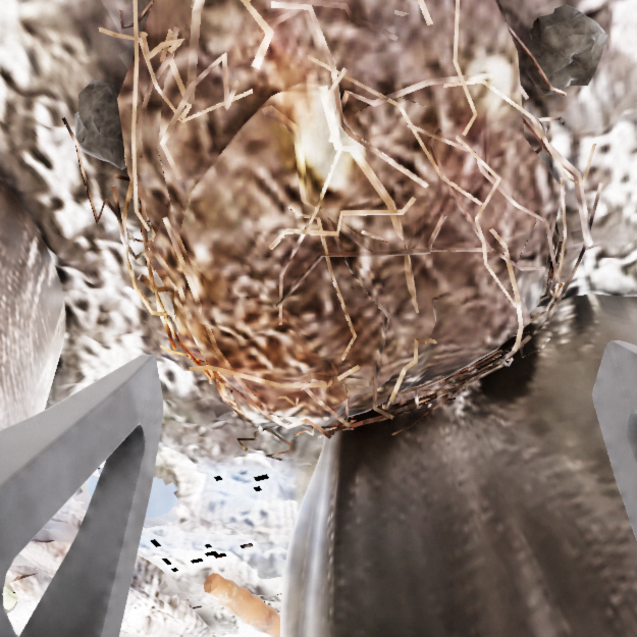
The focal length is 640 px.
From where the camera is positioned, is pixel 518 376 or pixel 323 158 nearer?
pixel 323 158

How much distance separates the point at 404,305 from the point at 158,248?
6.7 centimetres

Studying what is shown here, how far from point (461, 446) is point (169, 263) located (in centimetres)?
9.8

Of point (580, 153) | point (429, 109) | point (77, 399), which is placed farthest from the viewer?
point (580, 153)

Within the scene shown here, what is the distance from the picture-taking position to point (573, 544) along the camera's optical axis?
156 mm

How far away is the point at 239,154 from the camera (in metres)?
0.146

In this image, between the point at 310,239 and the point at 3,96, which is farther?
the point at 3,96

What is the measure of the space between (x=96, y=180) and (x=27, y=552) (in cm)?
20.8

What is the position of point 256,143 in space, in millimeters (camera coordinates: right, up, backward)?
(-14, 40, -144)

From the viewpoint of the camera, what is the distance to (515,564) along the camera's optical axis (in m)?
0.159

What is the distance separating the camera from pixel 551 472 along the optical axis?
17.0cm

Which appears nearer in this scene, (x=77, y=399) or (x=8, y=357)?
(x=77, y=399)

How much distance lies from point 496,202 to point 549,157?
4.1 cm

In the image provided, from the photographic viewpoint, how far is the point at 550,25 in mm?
155

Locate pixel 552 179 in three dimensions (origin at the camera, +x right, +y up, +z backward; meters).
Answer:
(0.059, 0.035, -0.162)

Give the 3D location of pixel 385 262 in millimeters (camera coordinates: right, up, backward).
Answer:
(16, 14, -154)

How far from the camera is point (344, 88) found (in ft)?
0.468

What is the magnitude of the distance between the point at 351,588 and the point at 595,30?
157 mm

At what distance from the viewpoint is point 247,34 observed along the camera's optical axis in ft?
0.451

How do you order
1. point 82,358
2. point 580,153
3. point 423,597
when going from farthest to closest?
1. point 82,358
2. point 580,153
3. point 423,597

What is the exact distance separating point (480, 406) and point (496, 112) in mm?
86

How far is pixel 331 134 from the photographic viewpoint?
0.139m

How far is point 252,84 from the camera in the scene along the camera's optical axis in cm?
14.4
